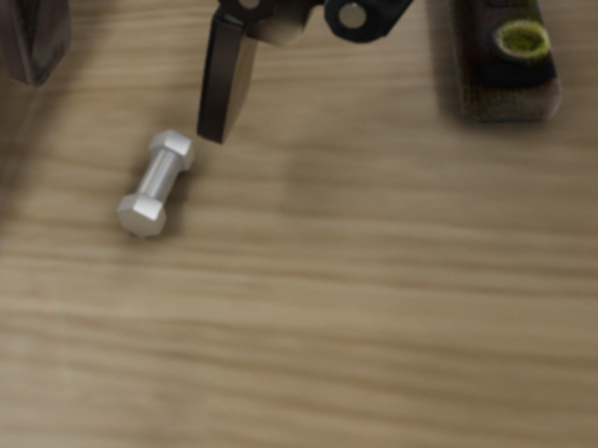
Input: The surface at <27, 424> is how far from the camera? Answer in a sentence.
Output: In this image, the depth of the surface at <27, 424> is roughly 158 millimeters.
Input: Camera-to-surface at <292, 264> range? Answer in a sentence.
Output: Measured from the camera, the surface at <292, 264> is 188 millimeters away.
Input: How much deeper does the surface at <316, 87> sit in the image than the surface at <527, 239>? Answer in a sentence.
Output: Relative to the surface at <527, 239>, the surface at <316, 87> is further back by 36 millimeters.
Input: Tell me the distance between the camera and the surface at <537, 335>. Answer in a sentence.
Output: The surface at <537, 335> sits 176 millimeters from the camera.
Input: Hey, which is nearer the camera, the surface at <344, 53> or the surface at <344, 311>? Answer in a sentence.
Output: Comparing the surface at <344, 53> and the surface at <344, 311>, the smaller distance from the camera belongs to the surface at <344, 311>.
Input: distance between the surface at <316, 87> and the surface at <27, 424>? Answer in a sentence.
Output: The segment joining the surface at <316, 87> and the surface at <27, 424> has a length of 137 millimeters.
